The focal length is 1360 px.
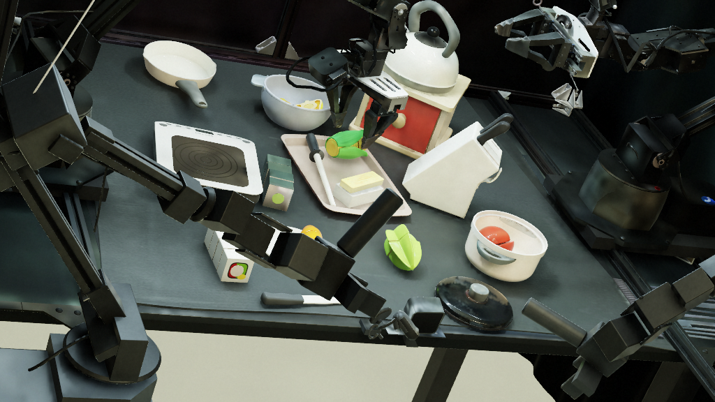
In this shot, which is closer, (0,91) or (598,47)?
(0,91)

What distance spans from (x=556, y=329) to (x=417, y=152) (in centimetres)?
63.9

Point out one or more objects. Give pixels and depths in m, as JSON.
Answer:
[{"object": "white kettle", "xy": [442, 72], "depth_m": 2.171}, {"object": "white container", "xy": [479, 247], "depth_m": 1.928}, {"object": "pot lid", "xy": [494, 308], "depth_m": 1.855}, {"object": "toy sharpening steel", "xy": [313, 145], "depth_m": 2.094}, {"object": "white knife block", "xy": [449, 192], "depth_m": 2.064}]

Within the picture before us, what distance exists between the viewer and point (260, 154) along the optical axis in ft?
6.766

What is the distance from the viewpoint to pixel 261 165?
203.3 cm

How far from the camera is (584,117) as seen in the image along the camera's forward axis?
255.4 centimetres

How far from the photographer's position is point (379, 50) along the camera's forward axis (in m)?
2.031

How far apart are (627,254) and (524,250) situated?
22.6cm

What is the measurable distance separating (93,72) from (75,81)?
398mm

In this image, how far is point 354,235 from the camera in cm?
140.0

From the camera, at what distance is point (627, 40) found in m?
1.997

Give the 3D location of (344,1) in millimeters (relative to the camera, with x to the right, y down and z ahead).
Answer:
(-22, -345, 2349)

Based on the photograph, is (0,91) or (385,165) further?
(385,165)

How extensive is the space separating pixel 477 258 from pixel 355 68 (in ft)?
1.108

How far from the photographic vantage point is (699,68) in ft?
6.663

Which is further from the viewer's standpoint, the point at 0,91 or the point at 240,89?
the point at 240,89

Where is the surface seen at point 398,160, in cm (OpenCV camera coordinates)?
(6.6, -6.6, 219.3)

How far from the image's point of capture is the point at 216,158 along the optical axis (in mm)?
1935
